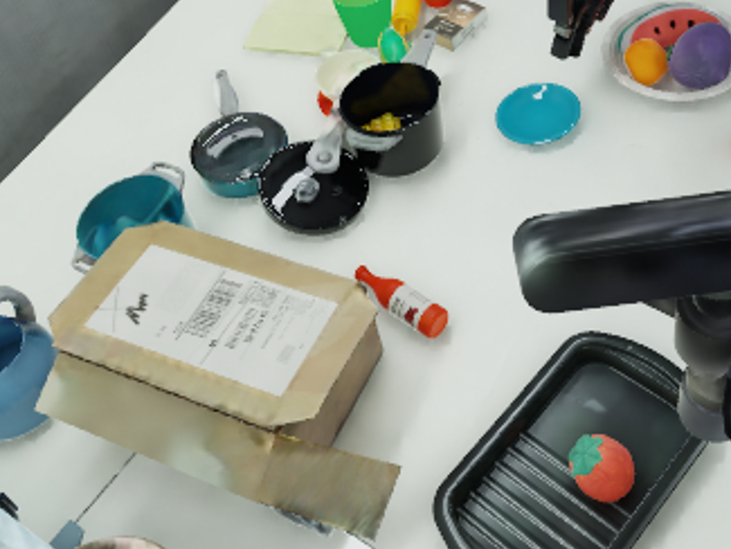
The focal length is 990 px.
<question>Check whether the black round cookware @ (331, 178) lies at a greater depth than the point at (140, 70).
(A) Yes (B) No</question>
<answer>B</answer>
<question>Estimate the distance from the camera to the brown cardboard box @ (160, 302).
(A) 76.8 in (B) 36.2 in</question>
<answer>B</answer>
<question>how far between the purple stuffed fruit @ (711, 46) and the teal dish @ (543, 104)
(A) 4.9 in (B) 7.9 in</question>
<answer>B</answer>
